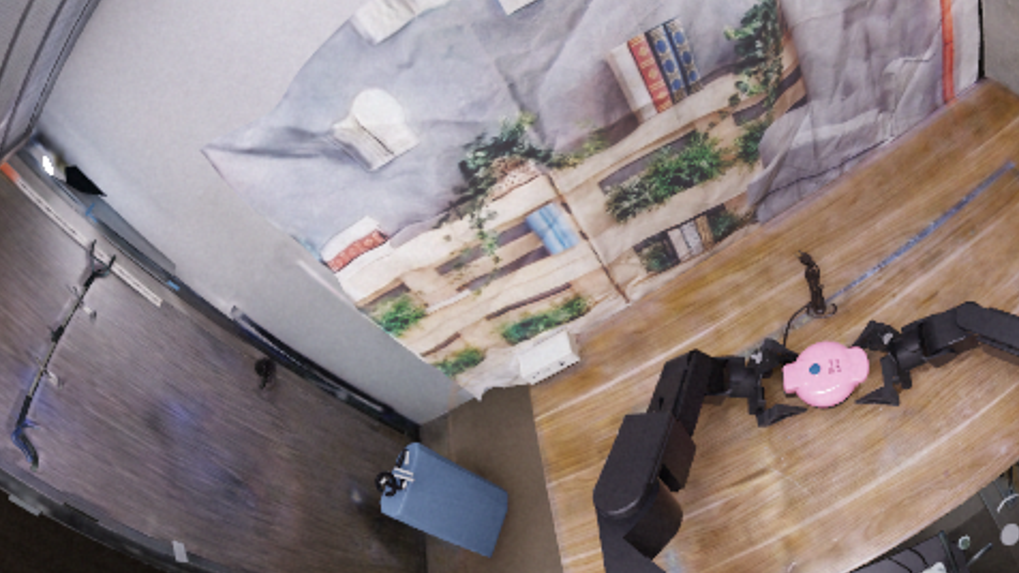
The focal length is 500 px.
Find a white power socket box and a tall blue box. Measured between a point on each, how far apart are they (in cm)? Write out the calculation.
White power socket box: pixel (546, 360), depth ≈ 113.4 cm
Tall blue box: pixel (452, 499), depth ≈ 171.2 cm
Difference across the image ≈ 78.2 cm
Depth difference = 171.2 - 113.4 = 57.8 cm
Distance = √(difference across the image² + depth difference²) = √(78.2² + 57.8²) = 97.2 cm
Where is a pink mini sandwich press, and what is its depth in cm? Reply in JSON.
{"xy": [823, 377], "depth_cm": 72.5}
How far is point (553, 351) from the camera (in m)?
1.140
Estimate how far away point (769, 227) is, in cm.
105.9
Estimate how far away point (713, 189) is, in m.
0.948
